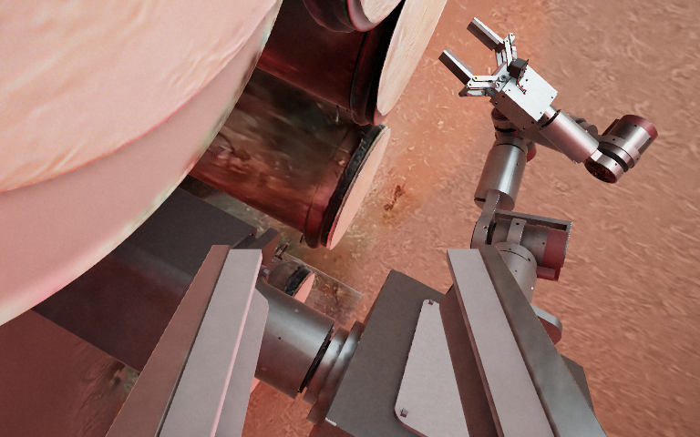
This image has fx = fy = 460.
**How close are the fingertips to the point at [431, 390], distance-wise?**
Distance is 37.0 cm.

**Give me the fingertip distance to the point at [124, 278].**
It's 41.8 cm.

**Check whether the point at [39, 285] sits less than 11 cm away from the jaw tips. Write 1 for yes and 0 for no.**
0

